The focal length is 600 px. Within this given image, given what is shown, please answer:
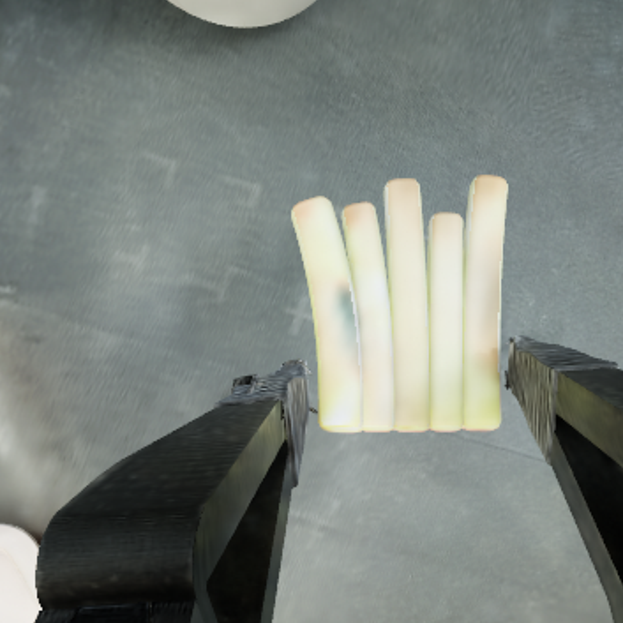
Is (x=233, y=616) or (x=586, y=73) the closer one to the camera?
(x=233, y=616)

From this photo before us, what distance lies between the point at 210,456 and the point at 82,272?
9.16 inches

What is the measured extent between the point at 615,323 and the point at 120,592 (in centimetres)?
27.4

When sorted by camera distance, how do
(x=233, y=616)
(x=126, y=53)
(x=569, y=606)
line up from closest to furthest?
(x=233, y=616), (x=569, y=606), (x=126, y=53)

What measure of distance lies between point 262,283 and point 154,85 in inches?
4.29

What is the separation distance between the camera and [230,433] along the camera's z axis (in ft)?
0.339

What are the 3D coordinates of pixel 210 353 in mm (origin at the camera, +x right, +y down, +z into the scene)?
(-48, 21, 297)

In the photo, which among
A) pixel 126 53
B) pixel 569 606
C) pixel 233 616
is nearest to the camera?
pixel 233 616

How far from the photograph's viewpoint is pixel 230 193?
29.9 centimetres

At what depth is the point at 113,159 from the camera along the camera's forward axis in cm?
30.3

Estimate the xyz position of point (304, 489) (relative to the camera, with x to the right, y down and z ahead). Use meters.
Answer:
(-0.003, 0.087, 0.292)

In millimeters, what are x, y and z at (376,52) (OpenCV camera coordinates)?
(32, -126, 297)

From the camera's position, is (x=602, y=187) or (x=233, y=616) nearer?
(x=233, y=616)

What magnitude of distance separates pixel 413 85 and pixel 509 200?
0.238 feet

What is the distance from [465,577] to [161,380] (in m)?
0.176

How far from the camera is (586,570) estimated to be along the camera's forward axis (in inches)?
11.10

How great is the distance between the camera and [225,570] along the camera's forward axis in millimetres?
110

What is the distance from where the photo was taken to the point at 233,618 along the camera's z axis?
0.339 ft

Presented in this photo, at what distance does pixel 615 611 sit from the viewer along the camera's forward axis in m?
0.102

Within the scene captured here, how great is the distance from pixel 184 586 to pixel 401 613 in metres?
0.250

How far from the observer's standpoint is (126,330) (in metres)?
0.299

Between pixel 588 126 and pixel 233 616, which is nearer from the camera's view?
pixel 233 616

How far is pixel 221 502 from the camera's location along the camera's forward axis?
8.3 cm
